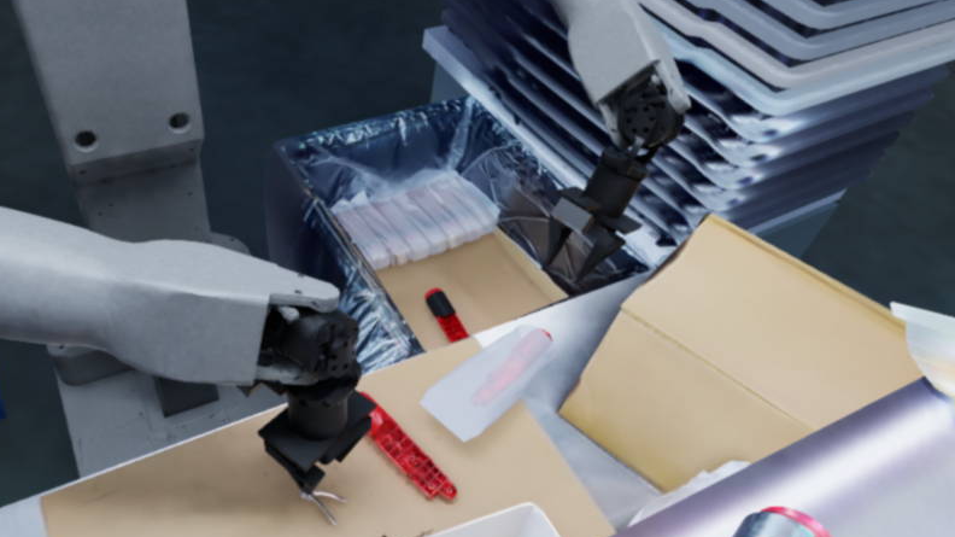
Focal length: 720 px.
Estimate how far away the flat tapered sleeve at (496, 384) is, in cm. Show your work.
Actual size ≈ 7.9 cm
Edge pixels: (472, 356), (513, 404)
Size in the image = √((513 − 472)² + (404 − 356)²) = 63 px
Depth = focal length × actual size ÷ size in the image = 720 × 7.9 ÷ 63 = 90.3 cm
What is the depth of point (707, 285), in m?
0.88
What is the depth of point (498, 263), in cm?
146.4
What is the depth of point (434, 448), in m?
0.87
